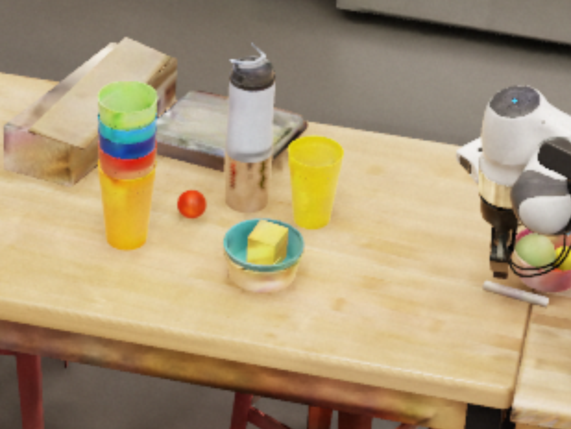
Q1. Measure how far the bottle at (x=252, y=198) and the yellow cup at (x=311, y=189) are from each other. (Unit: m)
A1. 0.11

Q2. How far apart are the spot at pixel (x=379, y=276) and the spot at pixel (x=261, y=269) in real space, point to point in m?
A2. 0.20

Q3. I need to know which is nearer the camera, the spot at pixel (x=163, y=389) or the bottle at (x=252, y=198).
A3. bottle at (x=252, y=198)

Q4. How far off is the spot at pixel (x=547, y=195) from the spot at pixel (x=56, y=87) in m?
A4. 0.98

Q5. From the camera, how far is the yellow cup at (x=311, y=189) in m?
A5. 3.69

